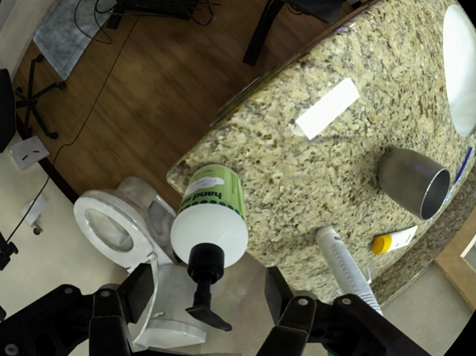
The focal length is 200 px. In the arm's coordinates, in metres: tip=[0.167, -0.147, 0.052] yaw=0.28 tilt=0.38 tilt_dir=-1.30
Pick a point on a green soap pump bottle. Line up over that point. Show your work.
Green soap pump bottle: pixel (222, 202)
Going straight down, the gripper lands at: (209, 265)
Offset right in the image ~ 0.009 m
Offset up in the image ~ 0.023 m
Image right, in the arm's axes = (cos(yaw), sin(yaw)) = (cos(0.28), sin(0.28)) = (0.961, 0.276)
Image up, in the arm's axes = (-sin(yaw), cos(yaw)) = (-0.276, 0.961)
Move = offset right * image right + offset up * image up = 0.009 * (0.961, 0.276) + 0.023 * (-0.276, 0.961) = (0.002, 0.025) m
New position = tip + move = (0.167, -0.147) + (0.002, 0.025) = (0.169, -0.122) m
Distance to move = sqrt(0.002**2 + 0.025**2) = 0.025 m
Lined up to begin with (within 0.02 m)? 0.025 >= 0.02, so no
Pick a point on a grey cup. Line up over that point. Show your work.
Grey cup: pixel (414, 174)
Going straight down, the gripper lands at: (209, 265)
Offset right in the image ~ 0.256 m
Offset up in the image ~ 0.038 m
Image right, in the arm's axes = (cos(yaw), sin(yaw)) = (cos(0.28), sin(0.28)) = (0.961, 0.276)
Image up, in the arm's axes = (-sin(yaw), cos(yaw)) = (-0.276, 0.961)
Move = offset right * image right + offset up * image up = 0.256 * (0.961, 0.276) + 0.038 * (-0.276, 0.961) = (0.236, 0.107) m
New position = tip + move = (0.167, -0.147) + (0.236, 0.107) = (0.403, -0.040) m
Distance to move = sqrt(0.236**2 + 0.107**2) = 0.259 m
Lined up to begin with (within 0.02 m)? 0.259 >= 0.02, so no
